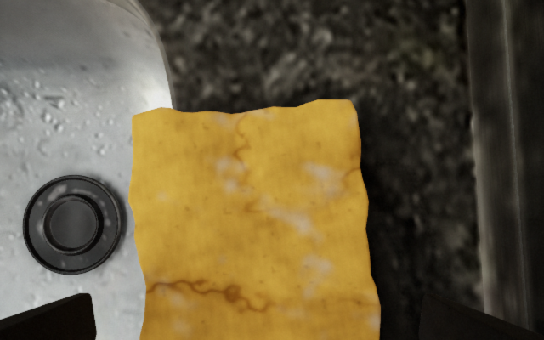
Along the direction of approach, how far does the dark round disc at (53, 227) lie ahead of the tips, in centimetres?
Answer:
About 14.5 centimetres
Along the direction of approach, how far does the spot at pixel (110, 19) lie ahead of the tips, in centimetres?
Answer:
About 10.4 centimetres
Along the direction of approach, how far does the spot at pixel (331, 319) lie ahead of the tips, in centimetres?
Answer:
About 0.5 centimetres
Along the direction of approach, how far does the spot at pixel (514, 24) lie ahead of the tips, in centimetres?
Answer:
About 3.6 centimetres
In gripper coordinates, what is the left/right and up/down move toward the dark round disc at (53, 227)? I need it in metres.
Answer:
0.155 metres left / 0.039 metres down
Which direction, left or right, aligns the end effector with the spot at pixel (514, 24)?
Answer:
Right
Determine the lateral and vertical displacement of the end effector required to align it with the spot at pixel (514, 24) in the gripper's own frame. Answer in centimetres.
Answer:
8.2 centimetres right / 8.0 centimetres up
